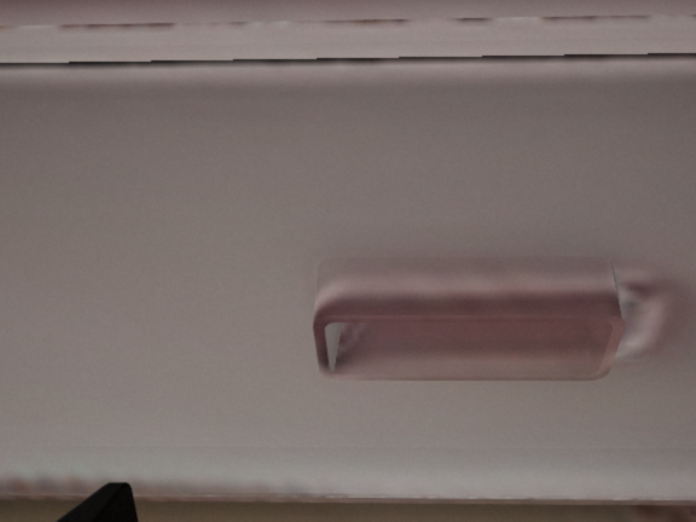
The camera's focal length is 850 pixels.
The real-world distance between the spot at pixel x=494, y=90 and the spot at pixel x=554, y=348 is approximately 5cm.
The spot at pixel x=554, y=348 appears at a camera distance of 14cm.
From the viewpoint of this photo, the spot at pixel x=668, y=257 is 13cm away.
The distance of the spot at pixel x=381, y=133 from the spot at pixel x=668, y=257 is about 5cm.
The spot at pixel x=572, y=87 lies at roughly 10cm from the camera.
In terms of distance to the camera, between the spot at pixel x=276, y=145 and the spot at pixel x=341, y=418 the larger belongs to the spot at pixel x=341, y=418.
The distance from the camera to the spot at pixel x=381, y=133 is 11cm.
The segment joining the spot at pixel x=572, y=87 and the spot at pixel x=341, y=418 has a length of 9cm.
